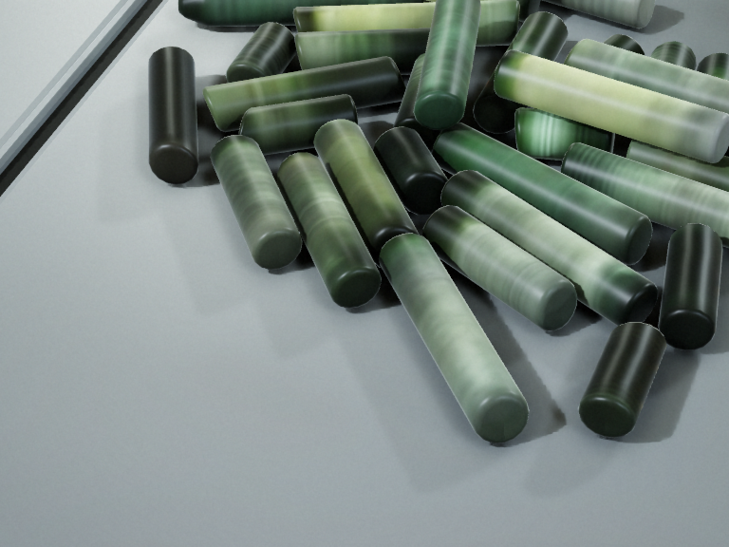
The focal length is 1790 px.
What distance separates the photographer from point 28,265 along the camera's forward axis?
279 millimetres

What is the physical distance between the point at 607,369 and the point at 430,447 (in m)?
0.026

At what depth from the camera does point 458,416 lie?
0.250 m

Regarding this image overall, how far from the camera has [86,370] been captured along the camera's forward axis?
10.22 inches

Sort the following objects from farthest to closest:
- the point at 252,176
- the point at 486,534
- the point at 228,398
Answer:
the point at 252,176 → the point at 228,398 → the point at 486,534

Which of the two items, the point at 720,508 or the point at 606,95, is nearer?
the point at 720,508

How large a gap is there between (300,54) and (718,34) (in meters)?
0.077

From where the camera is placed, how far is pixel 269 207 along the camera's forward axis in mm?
274

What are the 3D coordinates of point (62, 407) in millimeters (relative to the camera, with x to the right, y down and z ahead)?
(-43, 19, 254)

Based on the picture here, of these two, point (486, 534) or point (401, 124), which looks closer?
point (486, 534)

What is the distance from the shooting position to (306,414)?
0.824 feet

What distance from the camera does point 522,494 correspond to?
0.780 feet

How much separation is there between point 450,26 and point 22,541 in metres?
0.116

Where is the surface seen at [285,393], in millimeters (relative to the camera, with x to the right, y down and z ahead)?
(-11, 17, 254)

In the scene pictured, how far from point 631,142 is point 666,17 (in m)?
0.053

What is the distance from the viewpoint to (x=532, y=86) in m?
0.288

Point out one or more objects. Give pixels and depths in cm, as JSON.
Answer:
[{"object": "pale green cylinder", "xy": [481, 385], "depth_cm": 24.3}]

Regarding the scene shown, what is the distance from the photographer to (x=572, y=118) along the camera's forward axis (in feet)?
0.944
